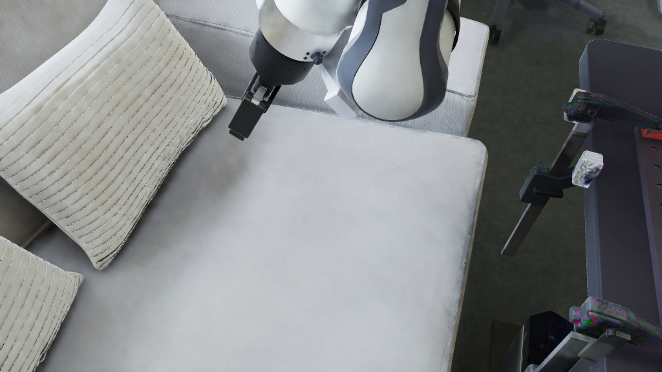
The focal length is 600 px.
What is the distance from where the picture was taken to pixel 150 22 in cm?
91.1

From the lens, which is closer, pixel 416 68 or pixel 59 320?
pixel 416 68

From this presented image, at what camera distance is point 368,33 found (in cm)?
49.2

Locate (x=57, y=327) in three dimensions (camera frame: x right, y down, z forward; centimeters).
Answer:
(-33.8, 17.4, 73.9)

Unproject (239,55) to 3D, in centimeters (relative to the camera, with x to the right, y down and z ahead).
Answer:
(-17.1, -24.3, 112.0)

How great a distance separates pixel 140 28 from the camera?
88.2 centimetres

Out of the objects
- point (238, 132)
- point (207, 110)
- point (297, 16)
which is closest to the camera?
point (297, 16)

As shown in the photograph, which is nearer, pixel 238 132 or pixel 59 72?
pixel 238 132

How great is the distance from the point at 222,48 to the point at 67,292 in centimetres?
54.9

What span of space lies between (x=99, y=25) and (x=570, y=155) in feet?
2.139

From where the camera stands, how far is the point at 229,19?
43.52 inches

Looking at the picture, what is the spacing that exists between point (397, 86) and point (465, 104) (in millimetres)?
555

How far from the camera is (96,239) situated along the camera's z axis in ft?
2.658

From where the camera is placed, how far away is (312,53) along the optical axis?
63.1cm

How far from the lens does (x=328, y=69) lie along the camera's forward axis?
2.126 feet

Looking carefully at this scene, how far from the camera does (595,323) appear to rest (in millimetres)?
412

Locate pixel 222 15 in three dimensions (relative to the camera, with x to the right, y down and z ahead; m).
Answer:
(-0.202, -0.317, 1.112)

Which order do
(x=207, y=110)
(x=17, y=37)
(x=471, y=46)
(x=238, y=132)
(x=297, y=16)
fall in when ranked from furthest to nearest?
(x=471, y=46) > (x=207, y=110) > (x=17, y=37) > (x=238, y=132) > (x=297, y=16)

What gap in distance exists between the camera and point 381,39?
0.490 m

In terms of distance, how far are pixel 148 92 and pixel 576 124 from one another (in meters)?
0.572

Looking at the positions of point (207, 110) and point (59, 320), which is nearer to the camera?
point (59, 320)

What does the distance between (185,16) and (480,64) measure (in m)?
0.549

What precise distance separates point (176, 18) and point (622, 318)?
0.946m
